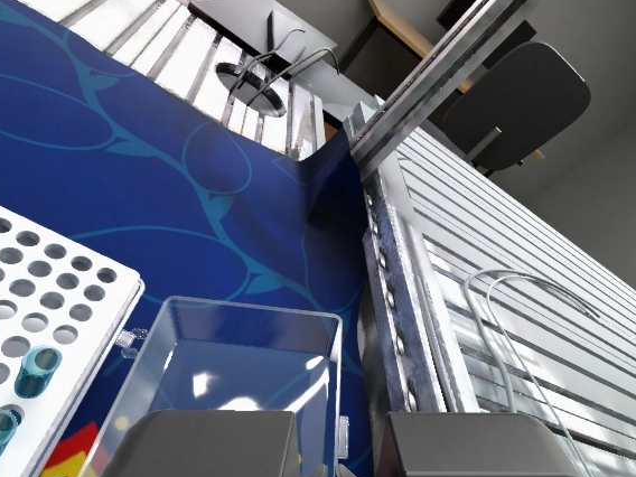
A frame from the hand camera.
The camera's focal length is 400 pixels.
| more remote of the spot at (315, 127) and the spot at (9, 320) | the spot at (315, 127) |
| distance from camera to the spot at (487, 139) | 74 in |
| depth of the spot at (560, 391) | 14 in |
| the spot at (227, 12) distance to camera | 24 in |
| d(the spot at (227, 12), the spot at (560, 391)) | 26 in |
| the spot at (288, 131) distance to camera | 21 in |
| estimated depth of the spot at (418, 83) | 14 in |
